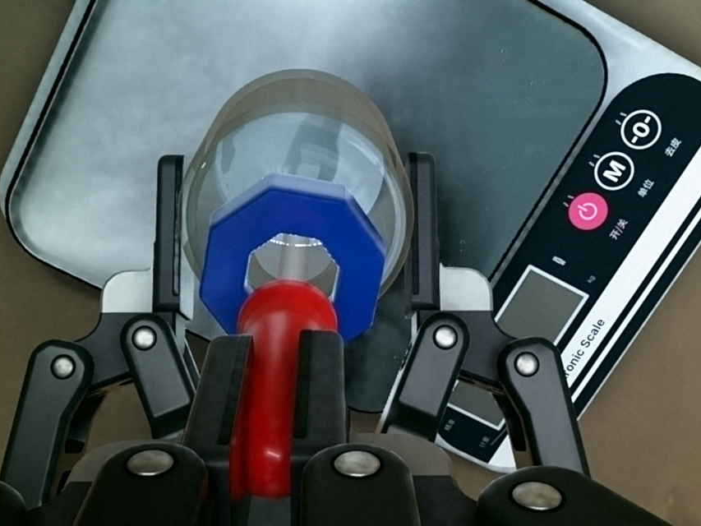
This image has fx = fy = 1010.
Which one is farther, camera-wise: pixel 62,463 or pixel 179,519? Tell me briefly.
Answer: Probably pixel 62,463.
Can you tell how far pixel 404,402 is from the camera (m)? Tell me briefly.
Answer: I'd say 0.226 m.
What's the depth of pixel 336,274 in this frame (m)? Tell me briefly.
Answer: Somewhere near 0.198 m.
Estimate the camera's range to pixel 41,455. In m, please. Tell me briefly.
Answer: Looks like 0.223 m.
